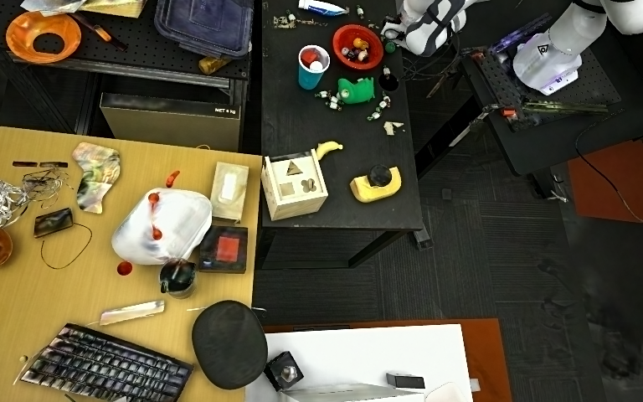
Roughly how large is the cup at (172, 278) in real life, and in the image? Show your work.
Real span: about 8.7 cm
Edges: (158, 278), (197, 278)
Span in the image = 197 - 158 = 39 px
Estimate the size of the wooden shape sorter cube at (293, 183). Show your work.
Real span: about 18.2 cm
Edges: (287, 154), (300, 215)
Span in the image = sqrt((300 - 287)^2 + (215 - 154)^2) = 62 px
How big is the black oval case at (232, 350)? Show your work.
Real span: about 20.6 cm
Edges: (212, 304), (247, 385)
Span in the image = sqrt((247 - 212)^2 + (385 - 304)^2) = 88 px
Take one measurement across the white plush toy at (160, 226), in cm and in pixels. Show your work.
Real span: about 23.0 cm
Edges: (112, 239), (211, 213)
Span in the image = sqrt((211 - 112)^2 + (239 - 213)^2) = 102 px
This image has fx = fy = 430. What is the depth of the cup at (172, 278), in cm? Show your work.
Depth = focal length * real span / span in the image = 430 * 8.7 / 39 = 95.9 cm
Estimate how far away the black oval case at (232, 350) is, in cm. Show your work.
Depth = focal length * real span / span in the image = 430 * 20.6 / 88 = 100.7 cm
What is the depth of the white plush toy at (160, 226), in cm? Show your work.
Depth = focal length * real span / span in the image = 430 * 23.0 / 102 = 97.0 cm
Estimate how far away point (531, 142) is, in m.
1.288
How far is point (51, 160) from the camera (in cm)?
113.3
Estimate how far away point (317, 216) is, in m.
1.265
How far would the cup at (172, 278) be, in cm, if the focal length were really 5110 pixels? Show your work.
Depth = focal length * real span / span in the image = 5110 * 8.7 / 39 = 1139.9 cm
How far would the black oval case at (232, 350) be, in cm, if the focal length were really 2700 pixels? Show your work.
Depth = focal length * real span / span in the image = 2700 * 20.6 / 88 = 632.0 cm
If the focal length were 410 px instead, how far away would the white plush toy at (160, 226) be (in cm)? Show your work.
Depth = focal length * real span / span in the image = 410 * 23.0 / 102 = 92.5 cm
